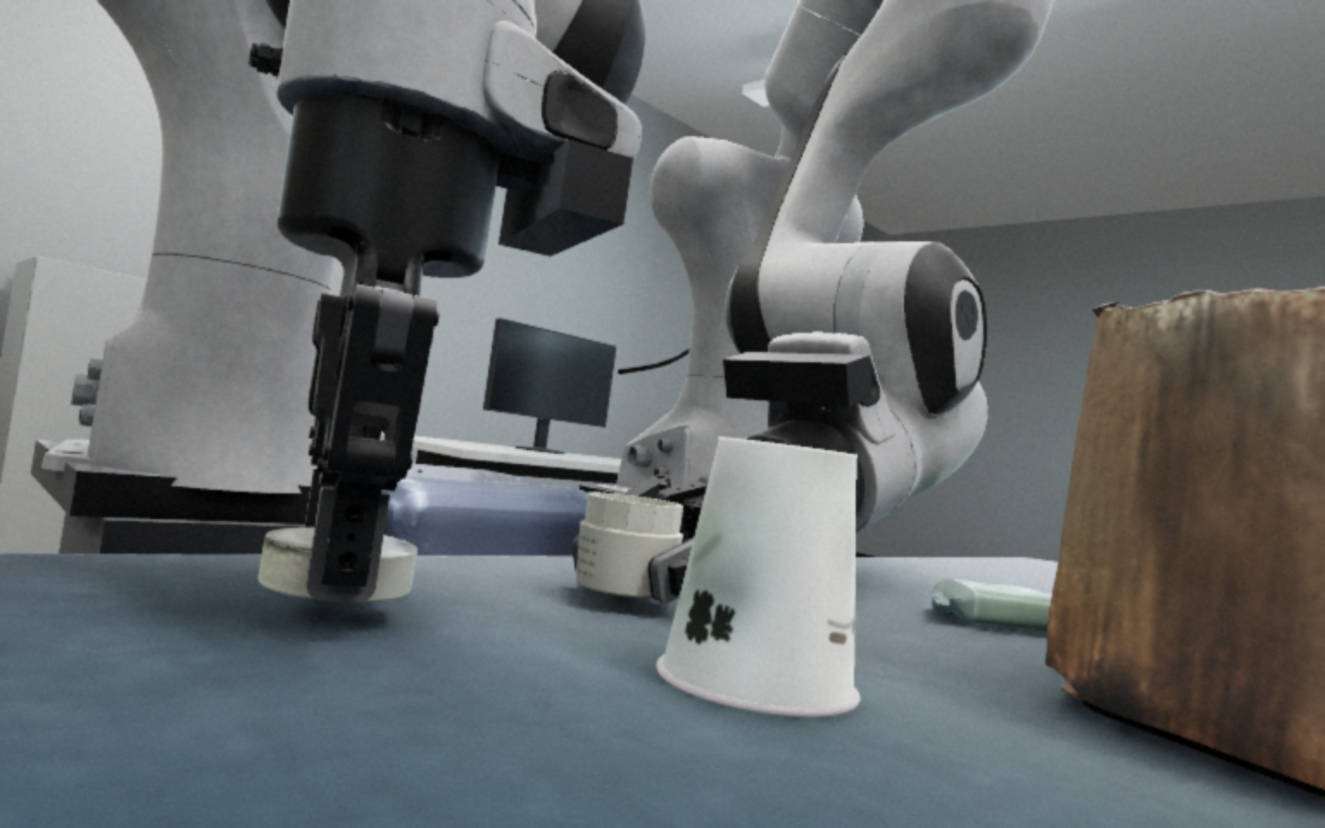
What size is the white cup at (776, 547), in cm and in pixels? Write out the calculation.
Actual size ~ 8.8 cm
Edge pixels: (754, 712), (790, 445)
Apparent size = sqrt((790 - 754)**2 + (712 - 445)**2) = 269 px
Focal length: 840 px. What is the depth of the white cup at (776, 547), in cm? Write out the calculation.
Depth = focal length * actual size / apparent size = 840 * 8.8 / 269 = 27.5 cm
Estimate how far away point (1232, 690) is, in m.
0.28
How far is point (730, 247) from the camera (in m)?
0.84
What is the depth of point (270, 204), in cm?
52.8
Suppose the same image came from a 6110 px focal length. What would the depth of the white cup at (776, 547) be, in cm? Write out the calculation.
Depth = focal length * actual size / apparent size = 6110 * 8.8 / 269 = 199.9 cm
